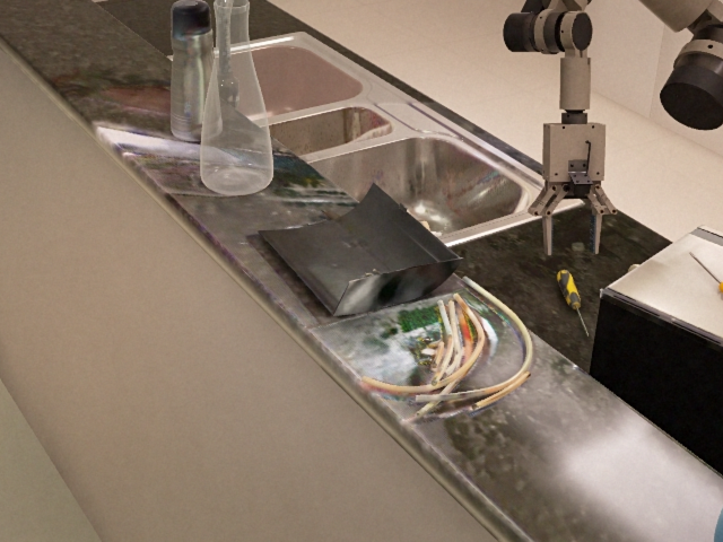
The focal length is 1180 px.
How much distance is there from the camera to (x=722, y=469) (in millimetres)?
1248

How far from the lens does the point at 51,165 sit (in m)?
2.091

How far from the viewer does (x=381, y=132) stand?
90.56 inches

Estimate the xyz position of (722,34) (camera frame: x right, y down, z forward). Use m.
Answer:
(0.558, -0.366, 1.819)

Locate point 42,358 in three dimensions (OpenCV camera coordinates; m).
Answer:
(-0.685, 0.188, 2.546)

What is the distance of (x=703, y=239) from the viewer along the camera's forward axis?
1.373 metres

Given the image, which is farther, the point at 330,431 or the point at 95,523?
the point at 95,523

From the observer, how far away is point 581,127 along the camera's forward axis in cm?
166.8

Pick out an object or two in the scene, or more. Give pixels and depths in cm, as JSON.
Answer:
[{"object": "glass carafe", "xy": [223, 151], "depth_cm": 153.4}, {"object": "long tube", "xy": [493, 390], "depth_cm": 120.4}, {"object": "black bent panel", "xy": [379, 219], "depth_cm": 148.3}, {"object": "yellow black screwdriver", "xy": [569, 293], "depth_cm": 171.2}]

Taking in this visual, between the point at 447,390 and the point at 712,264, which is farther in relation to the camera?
the point at 712,264

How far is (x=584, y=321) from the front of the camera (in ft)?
5.521

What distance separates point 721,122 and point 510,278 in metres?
0.412

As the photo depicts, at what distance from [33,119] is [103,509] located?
2.720 feet

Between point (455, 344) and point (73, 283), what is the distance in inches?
43.15

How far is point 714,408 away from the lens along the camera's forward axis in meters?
1.226

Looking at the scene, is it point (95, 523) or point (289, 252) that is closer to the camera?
point (289, 252)

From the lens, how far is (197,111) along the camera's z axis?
1.683 m

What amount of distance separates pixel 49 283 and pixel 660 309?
1429mm
